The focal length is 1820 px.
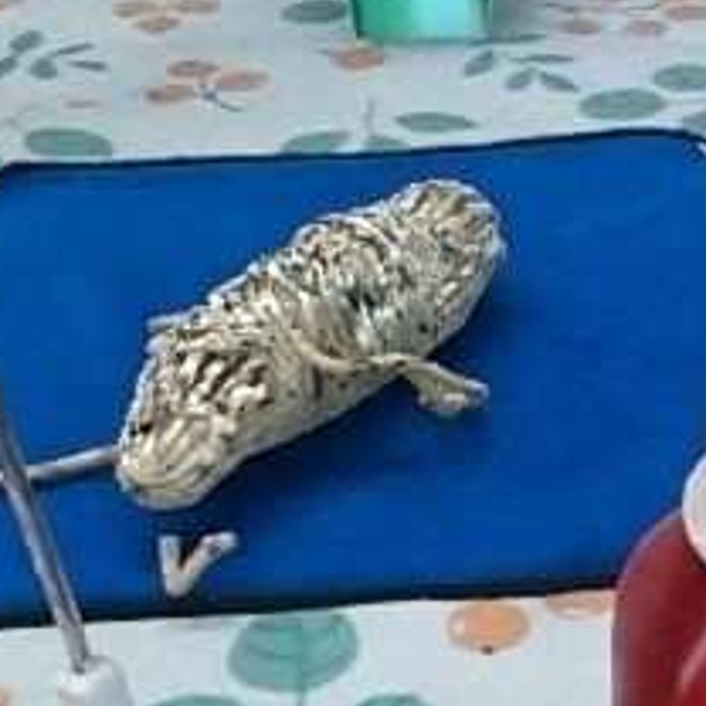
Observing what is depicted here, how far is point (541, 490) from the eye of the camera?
0.516 m

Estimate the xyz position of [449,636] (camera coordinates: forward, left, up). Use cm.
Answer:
(46.9, -2.5, -7.3)

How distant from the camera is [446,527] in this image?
0.505 meters

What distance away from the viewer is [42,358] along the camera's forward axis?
60.4 cm

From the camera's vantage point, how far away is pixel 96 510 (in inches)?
20.77

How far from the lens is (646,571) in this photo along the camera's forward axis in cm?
24.6

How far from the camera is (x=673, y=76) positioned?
76.7 centimetres

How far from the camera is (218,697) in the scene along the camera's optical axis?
45.8 cm

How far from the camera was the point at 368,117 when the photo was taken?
75.5cm

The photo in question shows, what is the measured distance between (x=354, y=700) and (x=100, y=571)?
0.090 m

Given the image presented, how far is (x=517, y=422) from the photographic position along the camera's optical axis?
0.548 meters

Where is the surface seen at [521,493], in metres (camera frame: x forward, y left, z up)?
(0.516, -0.048, -0.040)

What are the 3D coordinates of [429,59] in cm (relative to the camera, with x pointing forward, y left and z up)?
(80.4, -3.4, 12.9)
